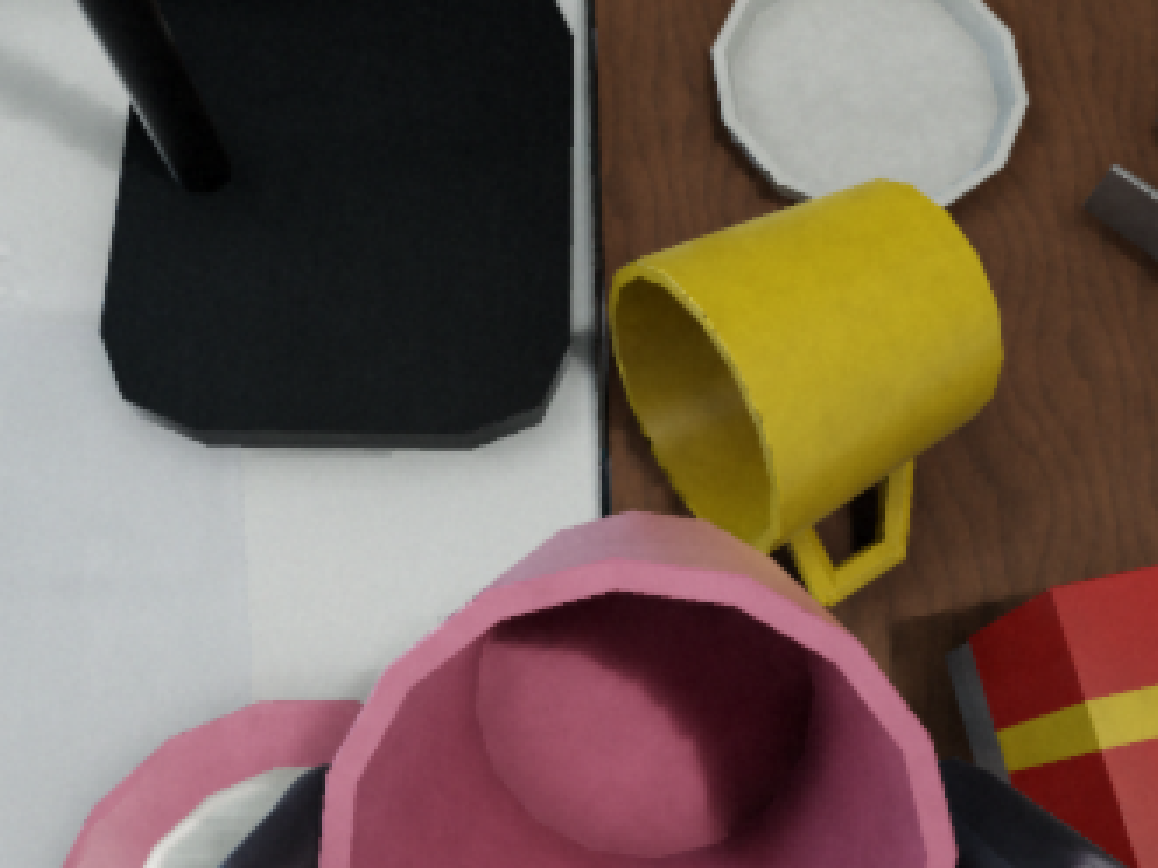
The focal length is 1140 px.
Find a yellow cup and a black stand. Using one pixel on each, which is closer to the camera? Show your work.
Yellow cup: pixel (862, 309), depth ≈ 20.3 cm
Black stand: pixel (271, 145), depth ≈ 25.6 cm
Comparison: 20.3 < 25.6
Closer to the camera: yellow cup
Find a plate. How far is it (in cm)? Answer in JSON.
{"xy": [830, 113], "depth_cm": 27.8}
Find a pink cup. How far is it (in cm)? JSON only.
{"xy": [655, 743], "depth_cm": 16.4}
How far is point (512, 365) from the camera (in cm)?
24.6
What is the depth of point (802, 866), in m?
0.145
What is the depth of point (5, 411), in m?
0.246
